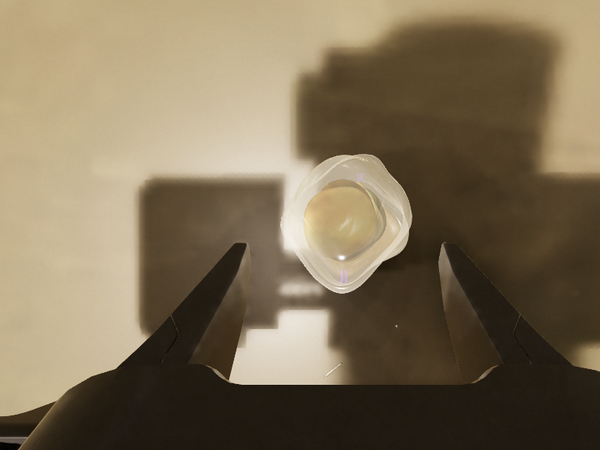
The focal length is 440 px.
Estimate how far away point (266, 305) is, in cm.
17.8
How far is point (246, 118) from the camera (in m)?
0.168
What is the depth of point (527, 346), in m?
0.101
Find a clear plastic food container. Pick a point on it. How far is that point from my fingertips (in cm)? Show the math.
Where the fingertips would meet: pixel (345, 254), depth ≈ 14.3 cm
Clear plastic food container: pixel (360, 216), depth ≈ 14.4 cm
Ahead = object depth − fingertip depth = 14.4 − 14.3 = 0.1 cm
Right of the fingertips ≈ 0.5 cm
Down from the fingertips ≈ -1.2 cm
Total distance = √(ahead² + right² + down²) = √(0.1² + 0.5² + (-1.2)²) = 1.3 cm
